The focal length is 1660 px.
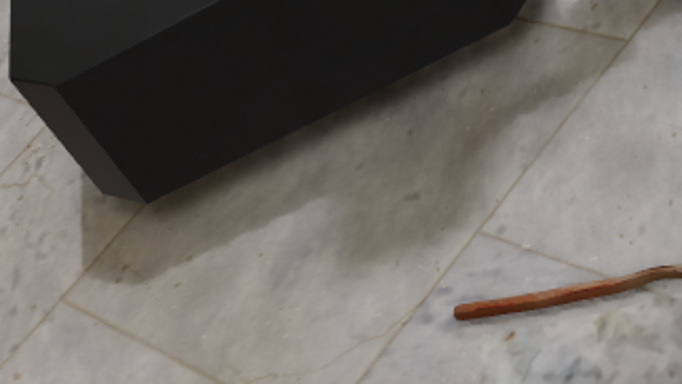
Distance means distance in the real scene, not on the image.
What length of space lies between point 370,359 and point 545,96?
37.4 cm

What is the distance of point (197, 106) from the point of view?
191.0cm

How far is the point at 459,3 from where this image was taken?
1.873m

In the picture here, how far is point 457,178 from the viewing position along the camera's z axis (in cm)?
183.0

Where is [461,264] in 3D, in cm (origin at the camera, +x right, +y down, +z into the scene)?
(12.5, 7.6, 173.7)

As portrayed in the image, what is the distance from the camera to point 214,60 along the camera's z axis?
1872mm

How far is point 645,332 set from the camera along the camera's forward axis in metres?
1.566

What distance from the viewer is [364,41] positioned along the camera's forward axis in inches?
74.28

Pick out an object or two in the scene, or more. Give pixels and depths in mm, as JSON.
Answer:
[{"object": "wooden stick", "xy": [672, 273], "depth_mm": 1586}]

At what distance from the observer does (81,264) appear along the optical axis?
6.687ft

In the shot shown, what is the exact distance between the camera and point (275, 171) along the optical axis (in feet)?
6.514

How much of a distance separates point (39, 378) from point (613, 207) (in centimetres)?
70.1

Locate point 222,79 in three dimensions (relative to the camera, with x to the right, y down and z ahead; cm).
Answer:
(-13.5, -12.9, 189.1)
